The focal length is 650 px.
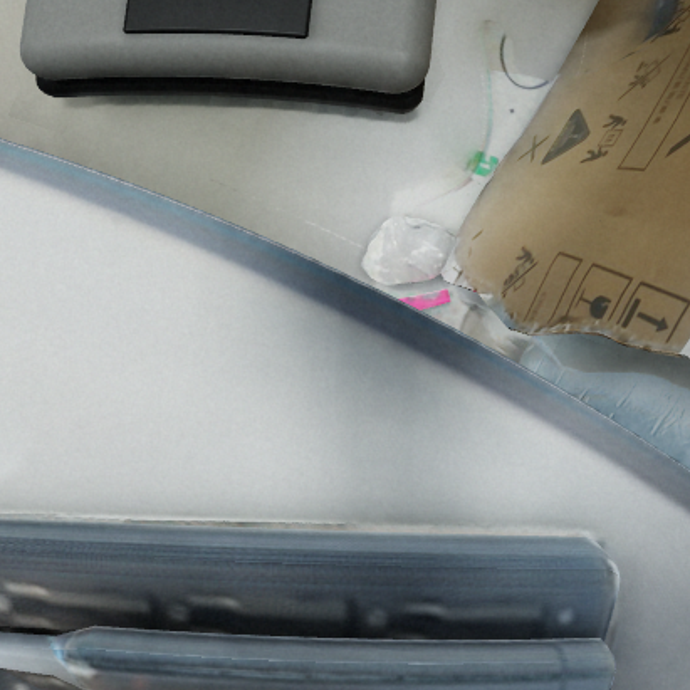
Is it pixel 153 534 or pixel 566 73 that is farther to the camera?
pixel 566 73

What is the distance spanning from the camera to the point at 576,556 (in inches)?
4.24

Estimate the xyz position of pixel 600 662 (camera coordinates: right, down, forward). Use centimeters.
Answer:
(4.6, 5.3, 9.8)

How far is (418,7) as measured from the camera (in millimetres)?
664

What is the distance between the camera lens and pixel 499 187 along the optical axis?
85.2 centimetres

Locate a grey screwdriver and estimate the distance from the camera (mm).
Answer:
(86, 648), 93 mm

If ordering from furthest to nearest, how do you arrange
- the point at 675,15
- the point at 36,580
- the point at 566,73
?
the point at 566,73
the point at 675,15
the point at 36,580

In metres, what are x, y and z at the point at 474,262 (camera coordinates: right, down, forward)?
(0.164, -0.109, 0.820)

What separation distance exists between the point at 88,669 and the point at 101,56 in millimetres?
720

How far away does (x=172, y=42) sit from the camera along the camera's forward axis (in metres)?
0.653

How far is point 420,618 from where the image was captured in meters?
0.104

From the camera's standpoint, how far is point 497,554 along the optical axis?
0.107 metres

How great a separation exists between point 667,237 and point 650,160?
0.402ft

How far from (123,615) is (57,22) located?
0.738 metres

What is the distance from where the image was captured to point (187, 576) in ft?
0.330

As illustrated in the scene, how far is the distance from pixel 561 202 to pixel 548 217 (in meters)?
0.023

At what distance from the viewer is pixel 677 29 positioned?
0.614 m

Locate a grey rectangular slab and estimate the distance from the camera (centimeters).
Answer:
(158, 591), 10.1 centimeters

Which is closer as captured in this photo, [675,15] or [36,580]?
[36,580]
